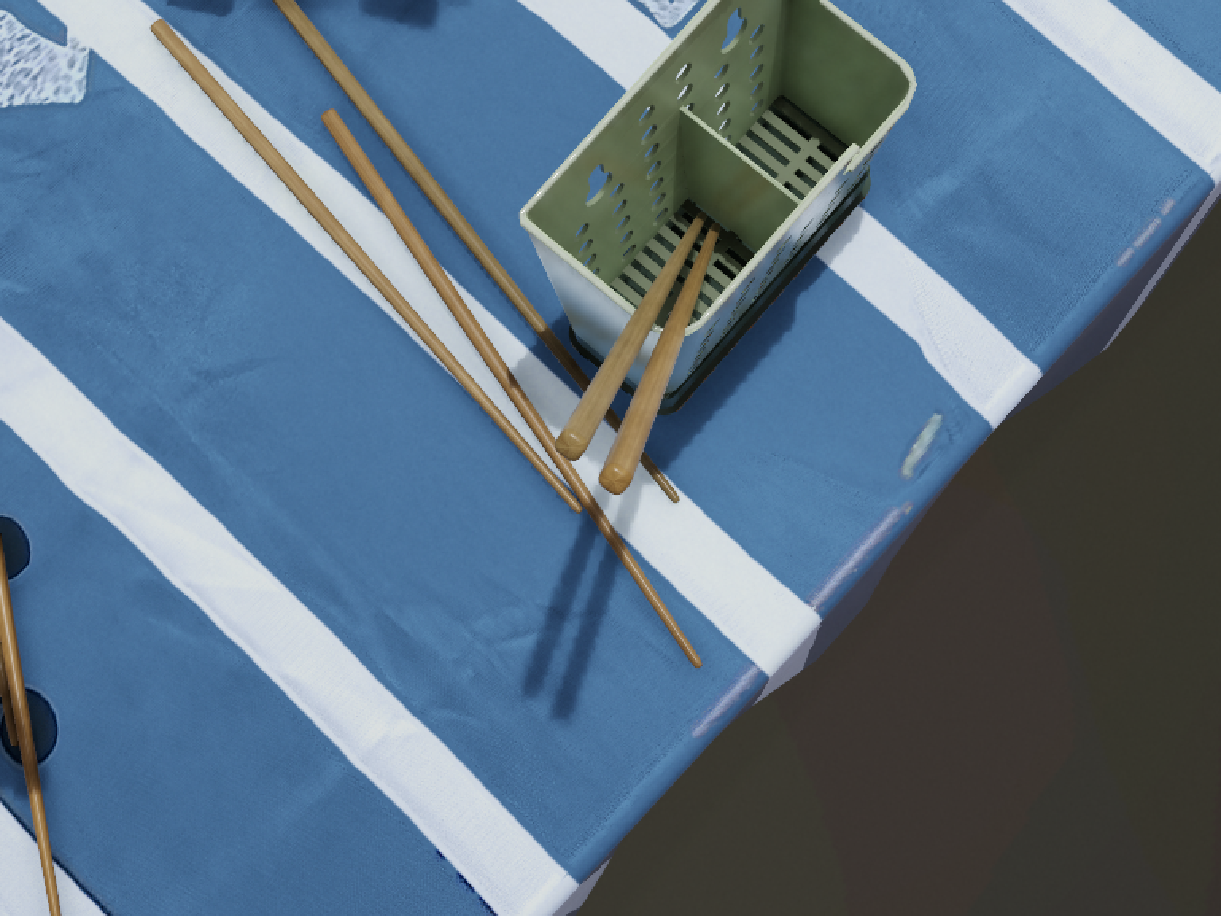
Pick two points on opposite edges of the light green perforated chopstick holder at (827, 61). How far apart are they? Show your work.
True size ≈ 14.6 cm
Edges: (573, 328), (847, 15)
Apparent size = √((847 − 573)² + (328 − 15)²) = 416 px
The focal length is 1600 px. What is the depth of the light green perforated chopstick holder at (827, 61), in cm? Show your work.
Distance from the camera = focal length × true size / apparent size = 1600 × 14.6 / 416 = 56.2 cm
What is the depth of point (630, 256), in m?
0.622
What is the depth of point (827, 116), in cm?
62.5
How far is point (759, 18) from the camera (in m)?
0.558
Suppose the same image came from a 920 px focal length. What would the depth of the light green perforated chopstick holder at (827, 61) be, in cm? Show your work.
Distance from the camera = focal length × true size / apparent size = 920 × 14.6 / 416 = 32.3 cm
